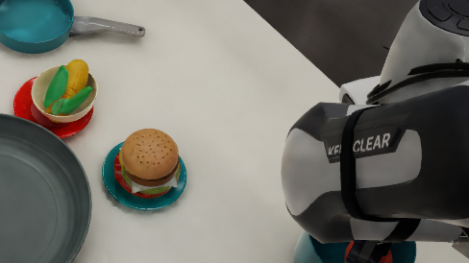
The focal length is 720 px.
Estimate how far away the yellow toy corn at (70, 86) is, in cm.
89.1
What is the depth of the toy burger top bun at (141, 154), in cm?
82.3
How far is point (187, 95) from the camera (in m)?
0.95
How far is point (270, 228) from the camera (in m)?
0.84
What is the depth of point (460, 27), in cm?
48.6
